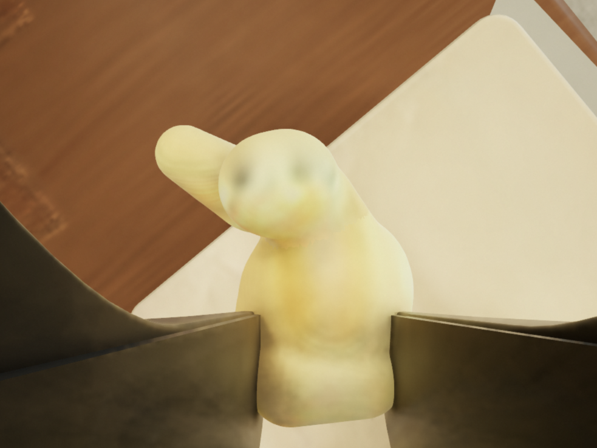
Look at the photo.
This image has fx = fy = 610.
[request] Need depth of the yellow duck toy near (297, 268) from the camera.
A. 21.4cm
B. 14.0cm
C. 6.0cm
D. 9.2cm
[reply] D. 9.2cm
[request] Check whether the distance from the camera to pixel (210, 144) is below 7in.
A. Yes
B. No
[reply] A. Yes
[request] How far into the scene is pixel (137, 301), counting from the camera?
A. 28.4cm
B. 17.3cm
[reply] A. 28.4cm
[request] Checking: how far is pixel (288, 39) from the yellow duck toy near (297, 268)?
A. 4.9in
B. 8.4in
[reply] B. 8.4in
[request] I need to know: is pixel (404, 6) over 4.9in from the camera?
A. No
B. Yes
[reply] B. Yes
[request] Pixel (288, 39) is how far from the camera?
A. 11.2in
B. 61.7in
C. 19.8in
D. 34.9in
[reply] A. 11.2in
